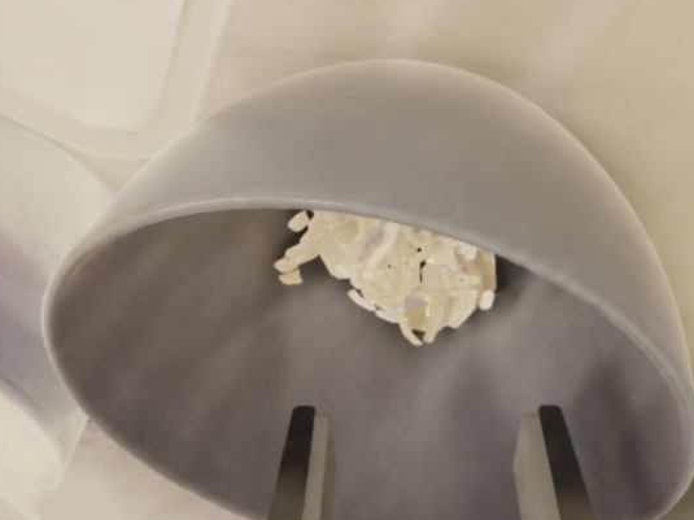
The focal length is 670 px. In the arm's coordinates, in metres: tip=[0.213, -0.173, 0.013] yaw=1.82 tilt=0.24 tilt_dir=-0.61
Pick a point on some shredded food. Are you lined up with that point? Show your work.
Shredded food: pixel (345, 223)
Going straight down, the gripper lands at: (467, 214)
Error right in the image ~ -0.034 m
Error up in the image ~ -0.008 m
Image right, in the arm's axes = (cos(yaw), sin(yaw)) = (cos(1.82), sin(1.82)) = (-0.247, 0.969)
Image up, in the arm's axes = (-sin(yaw), cos(yaw)) = (-0.969, -0.247)
Move = error right * image right + error up * image up = -0.034 * (-0.247, 0.969) + (-0.008) * (-0.969, -0.247) = (0.016, -0.031) m
Goal = tip + move = (0.213, -0.173) + (0.016, -0.031) = (0.229, -0.204) m
Length of the move = sqrt(0.016**2 + (-0.031)**2) = 0.035 m
Lined up (within 0.02 m)? 0.035 >= 0.02, so no
